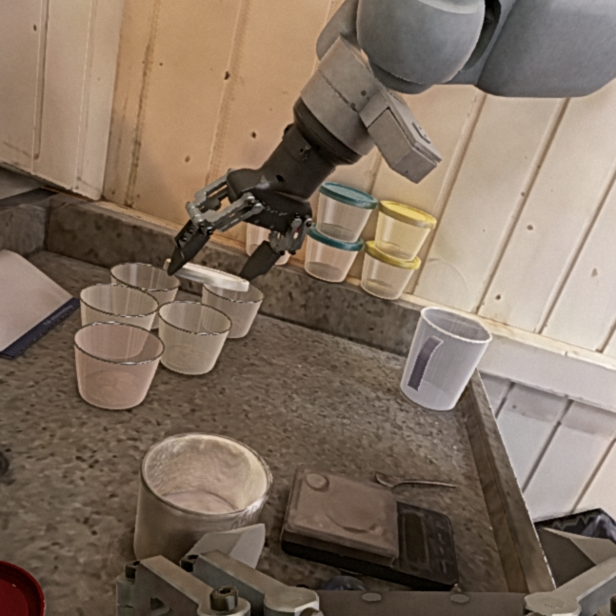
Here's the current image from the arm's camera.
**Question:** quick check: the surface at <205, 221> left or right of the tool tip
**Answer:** left

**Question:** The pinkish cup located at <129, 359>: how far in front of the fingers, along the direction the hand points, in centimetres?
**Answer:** 32.8 cm

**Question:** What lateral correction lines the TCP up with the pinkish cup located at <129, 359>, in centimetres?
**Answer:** 25.0 cm to the left

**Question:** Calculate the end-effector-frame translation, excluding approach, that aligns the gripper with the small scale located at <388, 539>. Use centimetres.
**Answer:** 0.1 cm to the left and 7.5 cm down

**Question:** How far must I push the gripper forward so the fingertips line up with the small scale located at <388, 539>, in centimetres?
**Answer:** 21.1 cm

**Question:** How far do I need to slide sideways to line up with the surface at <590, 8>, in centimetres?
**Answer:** 16.0 cm to the right

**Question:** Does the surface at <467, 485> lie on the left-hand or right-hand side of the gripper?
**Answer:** right

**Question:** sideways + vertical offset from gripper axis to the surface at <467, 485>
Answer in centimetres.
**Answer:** 8.2 cm to the right and 6.8 cm down

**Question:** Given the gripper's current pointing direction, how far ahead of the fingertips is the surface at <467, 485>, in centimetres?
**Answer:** 36.4 cm

